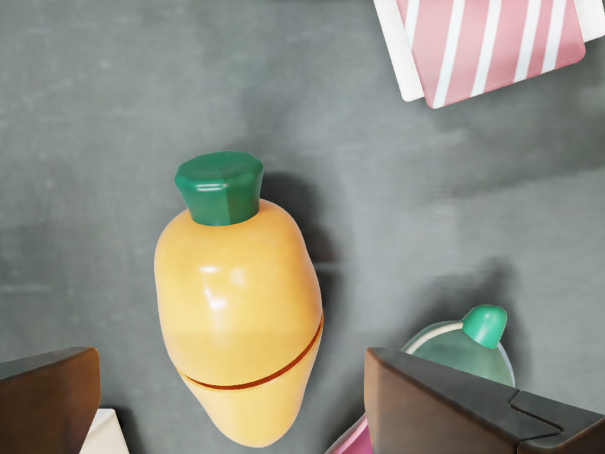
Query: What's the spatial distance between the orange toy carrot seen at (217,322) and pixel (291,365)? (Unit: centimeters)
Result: About 2 centimeters apart.
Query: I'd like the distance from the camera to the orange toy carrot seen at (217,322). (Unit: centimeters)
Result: I'd estimate 11 centimeters.
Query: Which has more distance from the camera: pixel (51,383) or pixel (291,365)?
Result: Pixel (291,365) sits farther back.
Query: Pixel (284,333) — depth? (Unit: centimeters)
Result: Roughly 12 centimeters from the viewpoint.
